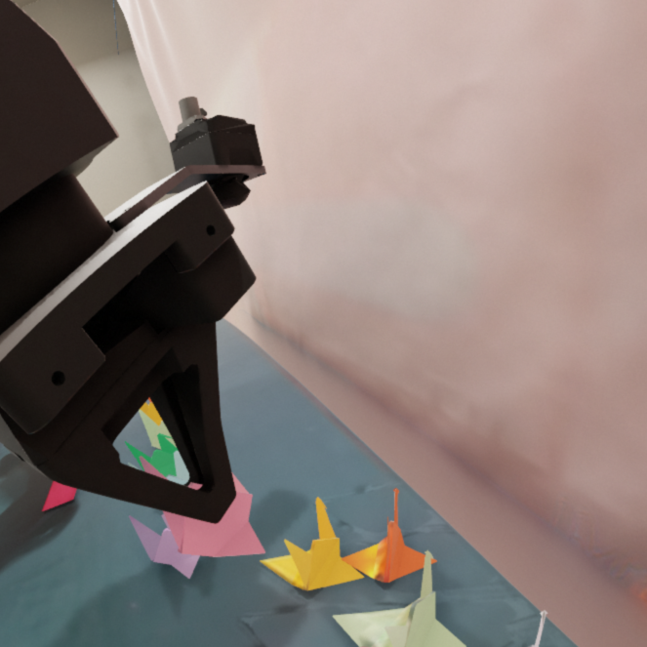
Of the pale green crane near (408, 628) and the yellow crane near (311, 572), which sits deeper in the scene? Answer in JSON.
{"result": "yellow crane"}
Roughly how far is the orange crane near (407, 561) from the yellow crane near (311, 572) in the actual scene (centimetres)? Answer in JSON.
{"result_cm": 4.8}
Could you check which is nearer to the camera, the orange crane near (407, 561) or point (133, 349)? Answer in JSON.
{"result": "point (133, 349)"}
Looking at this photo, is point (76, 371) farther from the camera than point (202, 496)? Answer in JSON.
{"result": false}
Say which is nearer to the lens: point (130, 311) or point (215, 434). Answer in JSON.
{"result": "point (130, 311)"}
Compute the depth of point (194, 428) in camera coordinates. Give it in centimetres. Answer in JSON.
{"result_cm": 13.6}
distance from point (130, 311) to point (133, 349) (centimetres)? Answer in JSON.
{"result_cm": 1.5}
